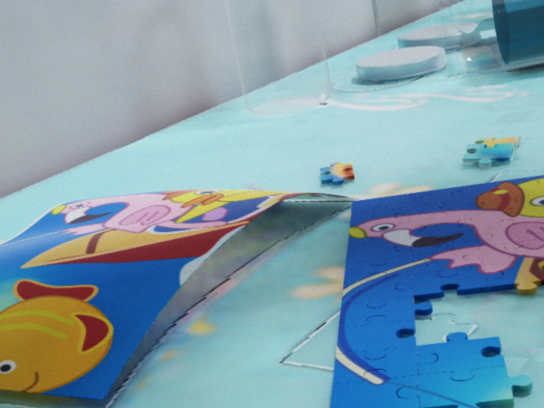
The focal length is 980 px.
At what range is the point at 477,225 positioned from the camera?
312 mm

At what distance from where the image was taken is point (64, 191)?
0.46m

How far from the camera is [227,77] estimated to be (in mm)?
596

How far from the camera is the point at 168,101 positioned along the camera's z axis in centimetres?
55.8

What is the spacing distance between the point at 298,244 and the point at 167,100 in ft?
0.80

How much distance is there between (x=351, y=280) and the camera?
288 millimetres

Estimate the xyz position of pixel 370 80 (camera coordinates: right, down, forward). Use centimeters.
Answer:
(5.6, -7.0, 56.4)

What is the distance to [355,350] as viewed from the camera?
0.24 meters

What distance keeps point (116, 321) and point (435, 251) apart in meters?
0.10

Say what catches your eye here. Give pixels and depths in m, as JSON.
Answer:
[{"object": "curled picture card", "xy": [4, 302], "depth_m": 0.287}, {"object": "partly built jigsaw puzzle", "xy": [380, 378], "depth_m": 0.228}]

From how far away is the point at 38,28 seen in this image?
19.11 inches

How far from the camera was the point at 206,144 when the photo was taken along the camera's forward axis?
19.57 inches

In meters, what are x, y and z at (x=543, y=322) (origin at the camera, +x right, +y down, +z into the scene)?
(0.068, 0.030, 0.246)
